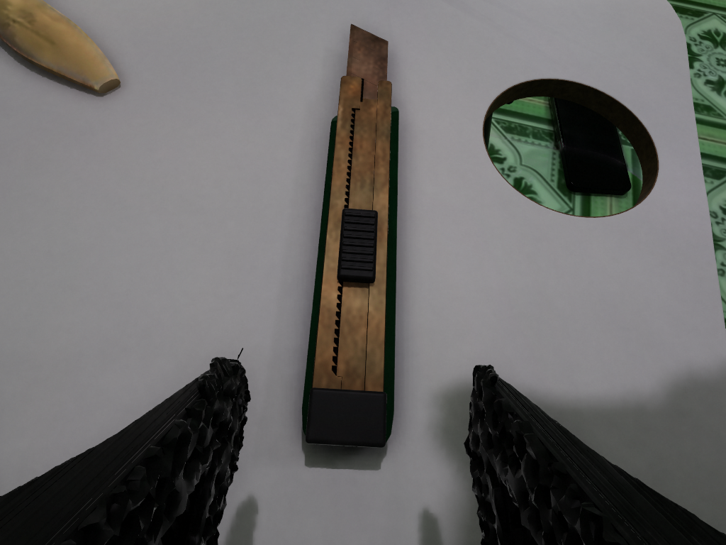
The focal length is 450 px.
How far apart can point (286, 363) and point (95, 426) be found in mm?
61

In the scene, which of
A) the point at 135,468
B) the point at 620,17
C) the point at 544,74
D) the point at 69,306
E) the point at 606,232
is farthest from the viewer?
the point at 620,17

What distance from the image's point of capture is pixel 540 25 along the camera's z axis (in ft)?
0.775

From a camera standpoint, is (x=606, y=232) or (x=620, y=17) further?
(x=620, y=17)

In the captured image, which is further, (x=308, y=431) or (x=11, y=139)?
(x=11, y=139)

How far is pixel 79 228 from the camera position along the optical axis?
169 mm

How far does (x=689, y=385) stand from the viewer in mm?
157

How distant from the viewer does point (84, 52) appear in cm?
19.8

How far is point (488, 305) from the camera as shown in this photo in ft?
0.544

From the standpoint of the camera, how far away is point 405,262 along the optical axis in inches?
6.74

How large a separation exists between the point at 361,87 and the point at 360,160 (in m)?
0.038

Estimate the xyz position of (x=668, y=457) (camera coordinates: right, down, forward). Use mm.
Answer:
(99, 60, 147)

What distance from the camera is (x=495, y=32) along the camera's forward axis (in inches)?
9.11

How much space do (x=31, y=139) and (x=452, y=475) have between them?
0.677 feet

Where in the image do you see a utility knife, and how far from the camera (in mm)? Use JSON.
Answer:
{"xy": [361, 218], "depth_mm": 161}

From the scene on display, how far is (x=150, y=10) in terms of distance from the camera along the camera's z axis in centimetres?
22.2

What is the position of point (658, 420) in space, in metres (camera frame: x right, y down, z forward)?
(0.099, 0.050, 0.152)

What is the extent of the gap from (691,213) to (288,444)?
0.609 feet
